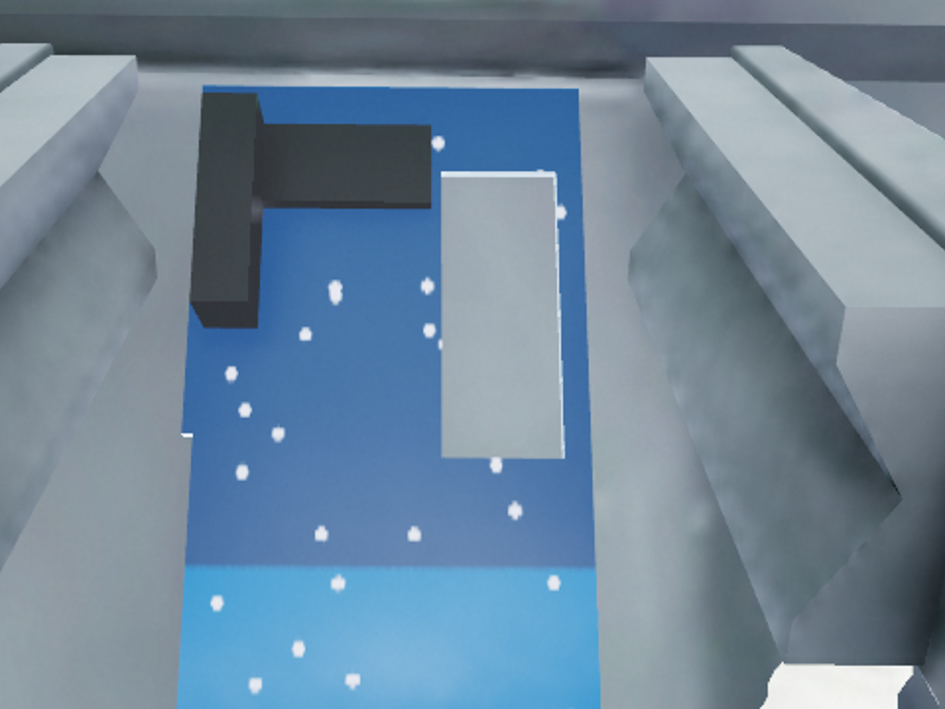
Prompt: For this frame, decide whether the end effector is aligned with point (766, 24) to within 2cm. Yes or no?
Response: No.

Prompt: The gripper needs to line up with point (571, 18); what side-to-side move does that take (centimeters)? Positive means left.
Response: -1.7

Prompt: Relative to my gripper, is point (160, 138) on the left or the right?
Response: left

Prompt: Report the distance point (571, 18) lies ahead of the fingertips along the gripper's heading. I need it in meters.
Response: 0.006

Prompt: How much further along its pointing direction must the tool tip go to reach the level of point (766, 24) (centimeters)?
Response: 0.7

